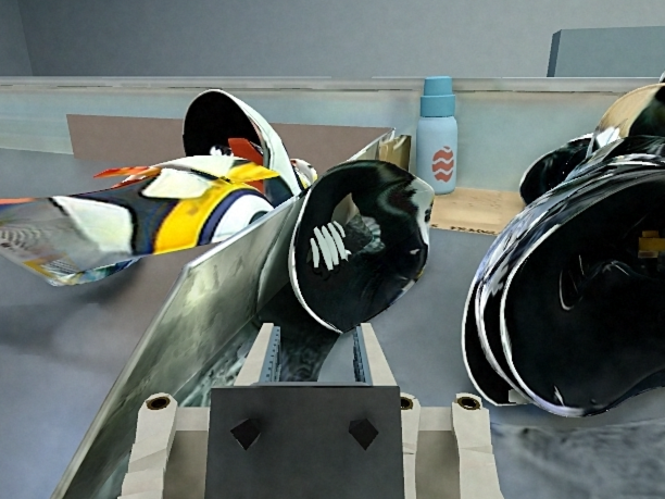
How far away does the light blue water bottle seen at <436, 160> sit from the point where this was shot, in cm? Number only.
72.1
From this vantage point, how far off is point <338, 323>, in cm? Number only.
37.2
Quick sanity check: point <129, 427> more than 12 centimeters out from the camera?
yes
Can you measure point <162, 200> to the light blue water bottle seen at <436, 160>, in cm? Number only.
53.3
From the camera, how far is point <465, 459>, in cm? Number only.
10.6
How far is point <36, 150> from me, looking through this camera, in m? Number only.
1.158
